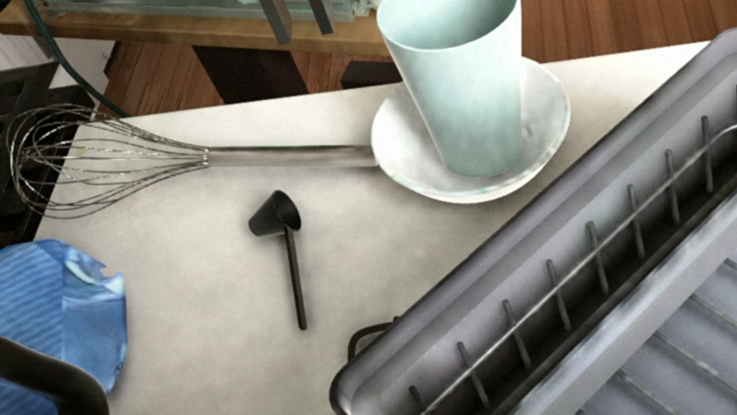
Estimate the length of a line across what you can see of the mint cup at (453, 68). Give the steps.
Actual size: about 7.6 cm
Edge pixels: (398, 68), (520, 68)
Size in the image = 520 - 398 = 122 px
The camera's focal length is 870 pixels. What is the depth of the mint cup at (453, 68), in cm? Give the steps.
Distance from the camera = focal length * actual size / size in the image = 870 * 7.6 / 122 = 54.2 cm
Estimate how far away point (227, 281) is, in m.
0.60
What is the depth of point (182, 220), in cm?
64.2
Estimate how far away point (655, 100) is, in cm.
44.3
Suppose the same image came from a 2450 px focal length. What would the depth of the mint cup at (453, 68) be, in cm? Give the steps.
Distance from the camera = focal length * actual size / size in the image = 2450 * 7.6 / 122 = 152.6 cm
